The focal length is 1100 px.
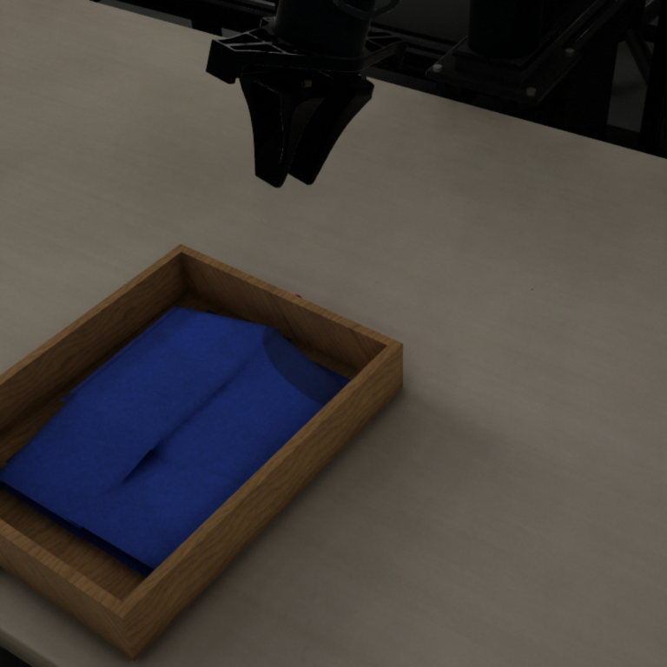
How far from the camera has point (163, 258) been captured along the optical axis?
2.823ft

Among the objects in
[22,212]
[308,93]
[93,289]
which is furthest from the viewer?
[22,212]

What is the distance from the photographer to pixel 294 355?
79.5 centimetres

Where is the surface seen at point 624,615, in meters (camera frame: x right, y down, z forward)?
(0.171, 0.166, 0.649)

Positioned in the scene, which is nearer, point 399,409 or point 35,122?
point 399,409

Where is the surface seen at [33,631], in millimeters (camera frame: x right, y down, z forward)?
(-179, 178, 657)

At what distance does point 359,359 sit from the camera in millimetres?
801

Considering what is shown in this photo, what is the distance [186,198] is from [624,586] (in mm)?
534

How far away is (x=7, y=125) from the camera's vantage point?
1114 mm

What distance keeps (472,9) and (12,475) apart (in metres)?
0.65

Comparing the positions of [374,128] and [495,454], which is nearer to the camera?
[495,454]

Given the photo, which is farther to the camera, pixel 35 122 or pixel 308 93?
pixel 35 122

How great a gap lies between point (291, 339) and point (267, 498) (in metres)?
0.16

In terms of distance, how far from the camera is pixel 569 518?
0.71 meters

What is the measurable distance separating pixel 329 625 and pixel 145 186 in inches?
20.07

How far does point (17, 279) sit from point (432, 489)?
0.41m

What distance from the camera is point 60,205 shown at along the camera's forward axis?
100.1 centimetres

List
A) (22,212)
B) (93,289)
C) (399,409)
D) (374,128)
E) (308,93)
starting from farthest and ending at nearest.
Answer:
(374,128)
(22,212)
(93,289)
(399,409)
(308,93)

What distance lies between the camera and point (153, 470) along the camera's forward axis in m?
0.72

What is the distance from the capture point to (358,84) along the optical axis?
2.278ft

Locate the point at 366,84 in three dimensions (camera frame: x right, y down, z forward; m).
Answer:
(0.021, -0.158, 0.699)

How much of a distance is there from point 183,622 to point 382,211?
0.44m

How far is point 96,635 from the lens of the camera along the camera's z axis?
0.65 m
